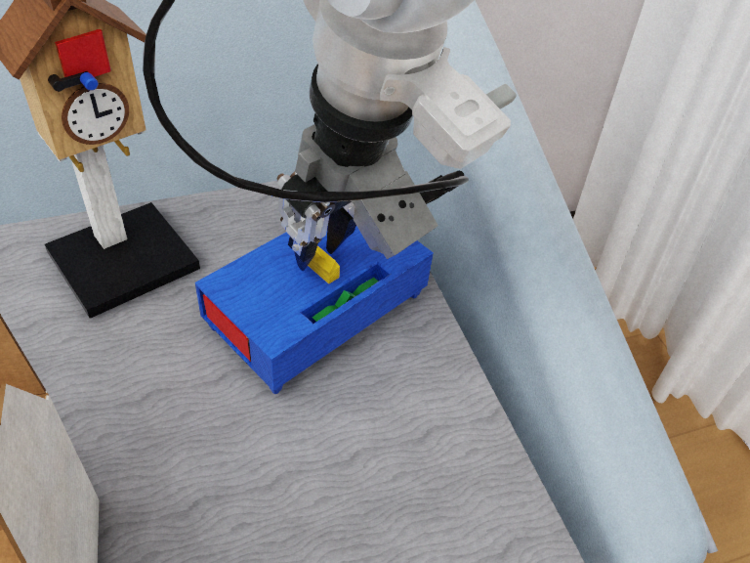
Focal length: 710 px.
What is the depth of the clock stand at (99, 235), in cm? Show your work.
True size: about 11.5 cm
Edges: (54, 264), (151, 202)
Apparent size = sqrt((151 - 54)^2 + (264 - 202)^2) = 115 px
Depth = focal length * true size / apparent size = 710 * 11.5 / 115 = 71.0 cm
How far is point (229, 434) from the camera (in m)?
0.573
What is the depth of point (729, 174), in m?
1.120
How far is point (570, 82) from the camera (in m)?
1.267
